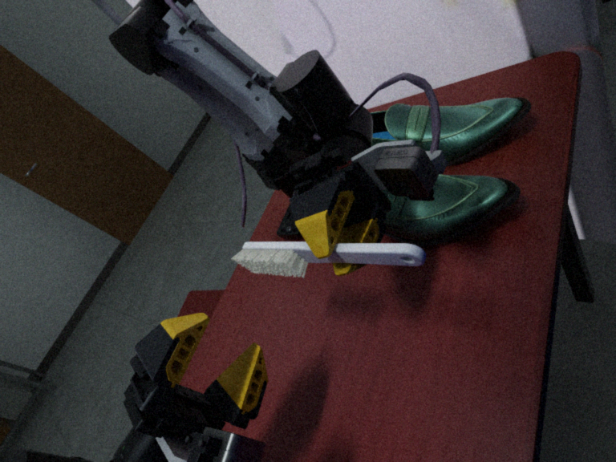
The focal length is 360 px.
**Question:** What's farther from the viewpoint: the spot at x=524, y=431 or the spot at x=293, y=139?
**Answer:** spot at x=293, y=139

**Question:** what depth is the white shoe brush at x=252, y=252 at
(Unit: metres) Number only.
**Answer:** 0.395

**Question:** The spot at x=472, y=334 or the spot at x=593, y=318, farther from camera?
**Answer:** spot at x=593, y=318

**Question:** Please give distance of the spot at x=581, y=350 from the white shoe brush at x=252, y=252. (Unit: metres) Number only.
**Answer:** 0.986

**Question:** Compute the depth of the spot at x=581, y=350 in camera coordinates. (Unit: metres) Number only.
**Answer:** 0.940

